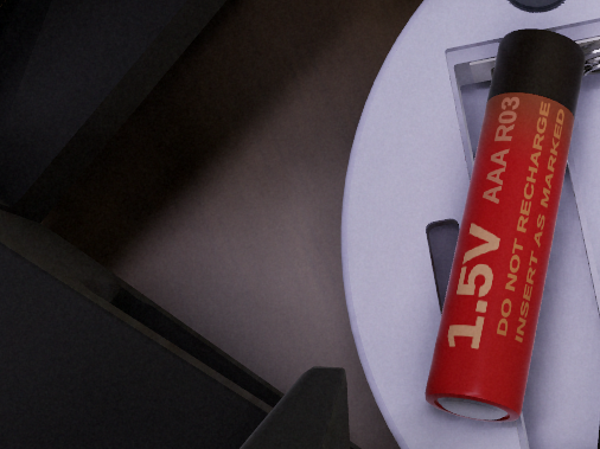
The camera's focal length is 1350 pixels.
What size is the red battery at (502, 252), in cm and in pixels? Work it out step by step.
True size: about 4.4 cm
Opposite edges: (469, 419), (547, 31)
Size in pixels = sqrt((547 - 469)^2 + (419 - 31)^2) = 396 px
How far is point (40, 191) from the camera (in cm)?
15.8
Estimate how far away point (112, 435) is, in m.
0.112
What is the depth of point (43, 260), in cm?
11.8
